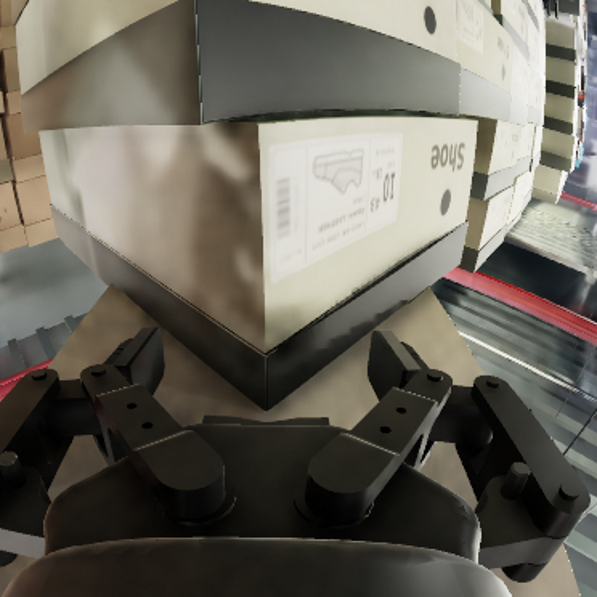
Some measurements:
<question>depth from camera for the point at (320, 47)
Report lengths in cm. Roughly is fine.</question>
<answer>12</answer>
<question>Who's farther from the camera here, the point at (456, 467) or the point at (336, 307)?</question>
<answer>point at (336, 307)</answer>
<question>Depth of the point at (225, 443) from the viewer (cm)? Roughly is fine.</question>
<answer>8</answer>
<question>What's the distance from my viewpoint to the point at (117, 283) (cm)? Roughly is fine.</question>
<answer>23</answer>
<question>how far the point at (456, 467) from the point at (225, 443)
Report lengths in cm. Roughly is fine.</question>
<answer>10</answer>
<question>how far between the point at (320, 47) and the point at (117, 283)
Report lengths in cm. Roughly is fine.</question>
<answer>19</answer>
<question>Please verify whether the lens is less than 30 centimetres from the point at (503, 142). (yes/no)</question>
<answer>no</answer>
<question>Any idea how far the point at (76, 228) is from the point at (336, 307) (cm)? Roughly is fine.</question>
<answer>23</answer>
